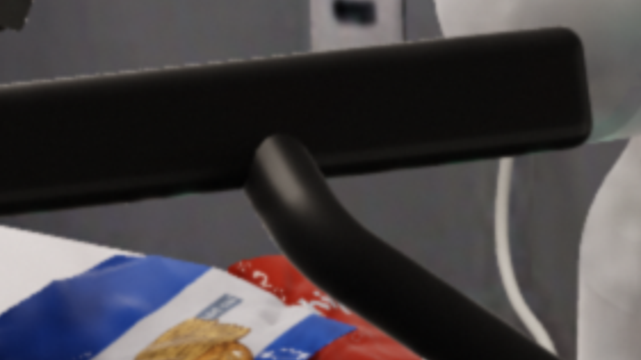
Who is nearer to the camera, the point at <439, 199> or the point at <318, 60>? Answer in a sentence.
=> I'd say the point at <318, 60>.
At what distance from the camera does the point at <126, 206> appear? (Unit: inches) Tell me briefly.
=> About 149.8 inches from the camera.
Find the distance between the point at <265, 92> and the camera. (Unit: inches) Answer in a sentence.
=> The point at <265, 92> sits about 46.1 inches away.
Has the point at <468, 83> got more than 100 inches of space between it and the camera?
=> Nope
